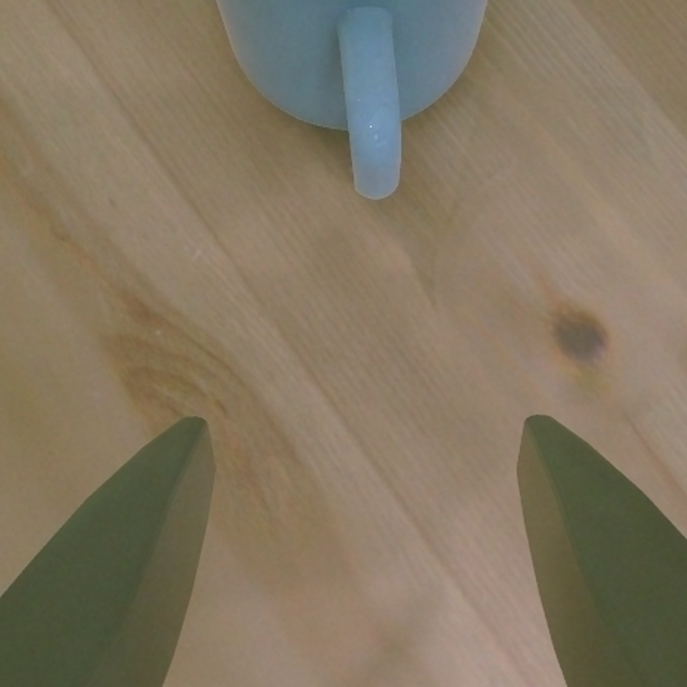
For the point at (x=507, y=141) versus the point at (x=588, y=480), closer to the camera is the point at (x=588, y=480).
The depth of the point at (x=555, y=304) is 0.201 metres.
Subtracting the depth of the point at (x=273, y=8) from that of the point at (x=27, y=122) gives 0.059 metres.
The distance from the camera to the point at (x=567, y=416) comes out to 0.196 metres.
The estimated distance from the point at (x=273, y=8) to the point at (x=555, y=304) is 0.114 metres.
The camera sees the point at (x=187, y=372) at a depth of 0.202 metres.
